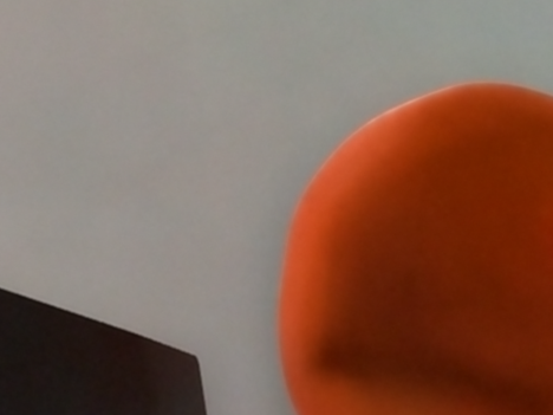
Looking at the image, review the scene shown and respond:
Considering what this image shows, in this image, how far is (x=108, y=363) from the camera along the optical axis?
75mm

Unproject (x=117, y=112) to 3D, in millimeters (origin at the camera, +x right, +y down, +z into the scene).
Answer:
(-39, -24, 201)

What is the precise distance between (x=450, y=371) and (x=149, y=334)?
89mm

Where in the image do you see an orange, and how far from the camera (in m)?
[503, 412], 0.084 m

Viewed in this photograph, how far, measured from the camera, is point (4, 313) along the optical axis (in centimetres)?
6.0

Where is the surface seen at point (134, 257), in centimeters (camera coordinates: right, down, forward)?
(-3.0, 1.1, 17.4)

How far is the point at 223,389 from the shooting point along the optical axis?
5.98 inches

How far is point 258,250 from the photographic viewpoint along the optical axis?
16.9 cm

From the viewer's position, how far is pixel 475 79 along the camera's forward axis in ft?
0.612

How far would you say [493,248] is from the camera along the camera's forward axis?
0.091 meters

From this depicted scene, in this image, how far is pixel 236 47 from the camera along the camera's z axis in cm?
20.8

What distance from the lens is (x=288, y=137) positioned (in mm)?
186

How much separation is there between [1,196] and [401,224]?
126mm
